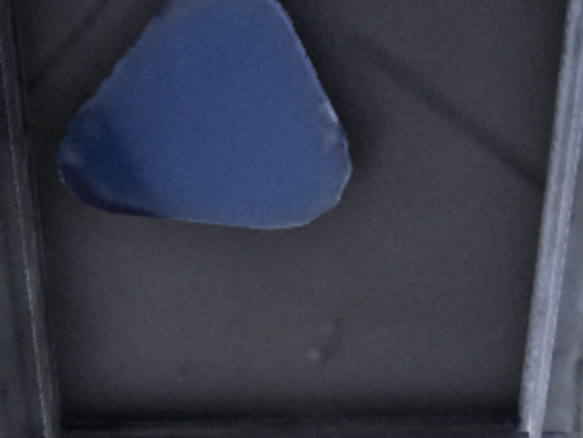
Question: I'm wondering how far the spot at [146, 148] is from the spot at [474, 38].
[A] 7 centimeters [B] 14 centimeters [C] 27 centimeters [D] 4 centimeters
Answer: [D] 4 centimeters

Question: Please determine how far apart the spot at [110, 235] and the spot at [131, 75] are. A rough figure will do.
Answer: 2 centimeters

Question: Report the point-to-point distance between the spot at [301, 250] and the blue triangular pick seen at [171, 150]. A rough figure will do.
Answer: 2 centimeters

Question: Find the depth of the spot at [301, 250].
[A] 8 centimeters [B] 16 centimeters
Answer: [B] 16 centimeters

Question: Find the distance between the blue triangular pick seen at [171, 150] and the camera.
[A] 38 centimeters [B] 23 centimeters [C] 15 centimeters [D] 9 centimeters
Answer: [C] 15 centimeters

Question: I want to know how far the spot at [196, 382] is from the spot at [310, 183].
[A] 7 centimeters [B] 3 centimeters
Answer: [B] 3 centimeters

